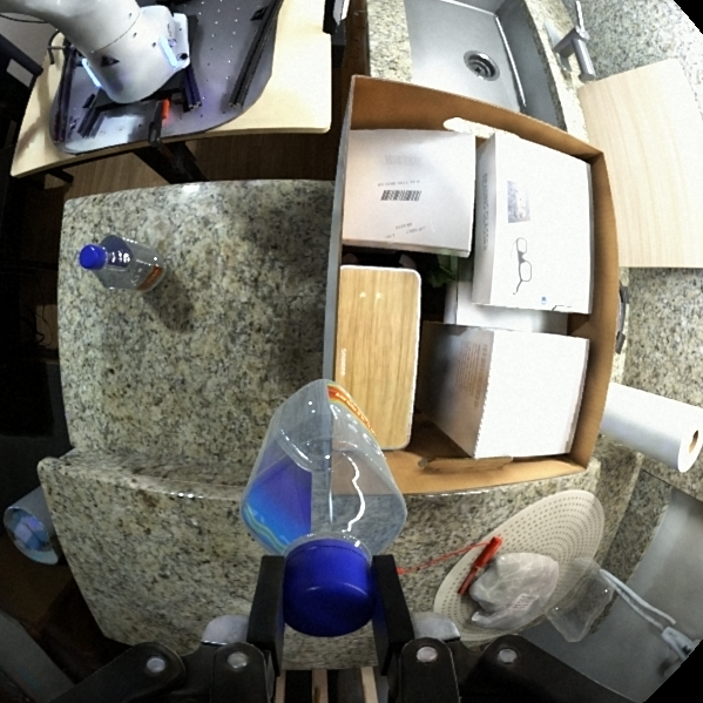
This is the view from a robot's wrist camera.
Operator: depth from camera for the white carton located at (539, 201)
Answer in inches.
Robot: 12.3
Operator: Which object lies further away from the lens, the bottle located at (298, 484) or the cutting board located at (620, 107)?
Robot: cutting board
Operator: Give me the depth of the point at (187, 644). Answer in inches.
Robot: 18.1
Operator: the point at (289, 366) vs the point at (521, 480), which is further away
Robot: point at (289, 366)
